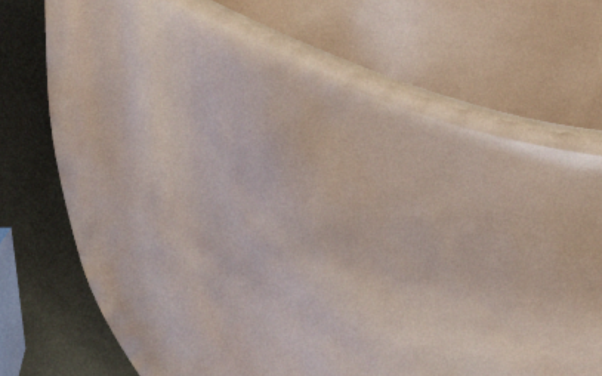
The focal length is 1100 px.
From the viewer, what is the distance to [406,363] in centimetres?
8.4

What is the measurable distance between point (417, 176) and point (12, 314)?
0.094 ft

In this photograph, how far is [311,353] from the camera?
0.09 metres

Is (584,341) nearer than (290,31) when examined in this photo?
Yes

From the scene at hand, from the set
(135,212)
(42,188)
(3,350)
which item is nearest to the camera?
(3,350)

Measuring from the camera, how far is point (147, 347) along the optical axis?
98 mm

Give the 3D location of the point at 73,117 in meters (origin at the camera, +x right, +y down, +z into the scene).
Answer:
(-0.019, -0.006, 0.092)

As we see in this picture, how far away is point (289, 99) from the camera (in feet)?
0.25

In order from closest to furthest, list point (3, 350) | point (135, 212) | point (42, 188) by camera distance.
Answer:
1. point (3, 350)
2. point (135, 212)
3. point (42, 188)

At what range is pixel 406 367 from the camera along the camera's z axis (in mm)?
84

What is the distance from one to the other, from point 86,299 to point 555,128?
0.08 m

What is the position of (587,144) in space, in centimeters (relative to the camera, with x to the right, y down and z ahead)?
(1.9, -0.3, 7.4)

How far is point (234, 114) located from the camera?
0.260 ft

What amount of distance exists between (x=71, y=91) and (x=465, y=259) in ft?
0.12

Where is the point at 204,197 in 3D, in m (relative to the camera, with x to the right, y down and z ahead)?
(-0.007, 0.001, 0.083)

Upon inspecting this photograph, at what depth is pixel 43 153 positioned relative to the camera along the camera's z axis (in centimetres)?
14.1

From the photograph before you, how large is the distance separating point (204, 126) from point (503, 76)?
0.249ft

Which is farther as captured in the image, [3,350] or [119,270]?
[119,270]

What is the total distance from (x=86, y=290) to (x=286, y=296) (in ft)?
0.20

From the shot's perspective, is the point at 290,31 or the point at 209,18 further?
the point at 290,31

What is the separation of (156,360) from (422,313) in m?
0.03

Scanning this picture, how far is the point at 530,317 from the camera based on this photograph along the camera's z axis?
8.0cm

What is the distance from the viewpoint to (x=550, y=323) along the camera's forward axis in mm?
80
